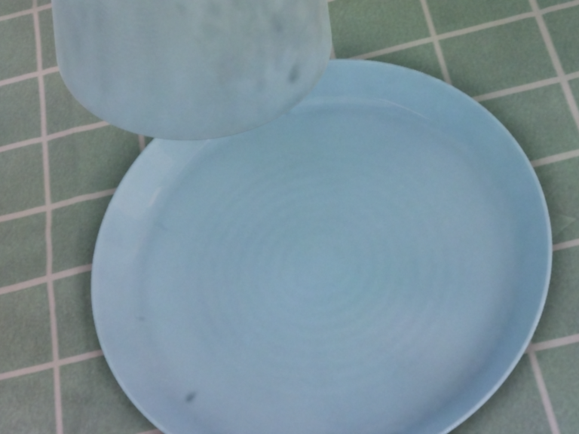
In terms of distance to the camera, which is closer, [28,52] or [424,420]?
[424,420]

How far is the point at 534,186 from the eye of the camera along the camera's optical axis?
0.419 m

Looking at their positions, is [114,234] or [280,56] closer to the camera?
[280,56]

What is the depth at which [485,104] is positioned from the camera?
46.4 cm

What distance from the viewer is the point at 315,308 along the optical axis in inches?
16.90

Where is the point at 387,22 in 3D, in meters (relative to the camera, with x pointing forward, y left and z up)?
(0.497, -0.045, 0.089)

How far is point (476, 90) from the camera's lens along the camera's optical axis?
469 millimetres

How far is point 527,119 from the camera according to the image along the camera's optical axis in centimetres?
45.7

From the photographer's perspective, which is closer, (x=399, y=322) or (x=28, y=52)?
(x=399, y=322)

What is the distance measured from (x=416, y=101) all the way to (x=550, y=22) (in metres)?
0.075

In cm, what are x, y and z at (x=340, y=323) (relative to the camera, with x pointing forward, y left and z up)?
(42.4, -2.0, -4.2)

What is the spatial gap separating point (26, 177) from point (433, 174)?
18.8cm

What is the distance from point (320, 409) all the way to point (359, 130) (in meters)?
0.126

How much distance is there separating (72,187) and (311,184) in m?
0.112

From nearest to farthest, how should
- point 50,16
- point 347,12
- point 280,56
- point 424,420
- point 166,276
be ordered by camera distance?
point 280,56
point 424,420
point 166,276
point 347,12
point 50,16

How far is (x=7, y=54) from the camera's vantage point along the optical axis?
535mm

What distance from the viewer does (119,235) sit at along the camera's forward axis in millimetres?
453

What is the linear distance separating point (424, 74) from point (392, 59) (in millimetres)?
36

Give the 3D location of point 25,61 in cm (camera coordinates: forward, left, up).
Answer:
(53.0, 13.0, 7.7)

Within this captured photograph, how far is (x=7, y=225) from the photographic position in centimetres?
48.5

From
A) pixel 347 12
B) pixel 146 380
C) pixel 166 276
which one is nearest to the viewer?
pixel 146 380

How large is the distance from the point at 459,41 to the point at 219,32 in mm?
254

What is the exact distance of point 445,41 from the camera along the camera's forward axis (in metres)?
0.486
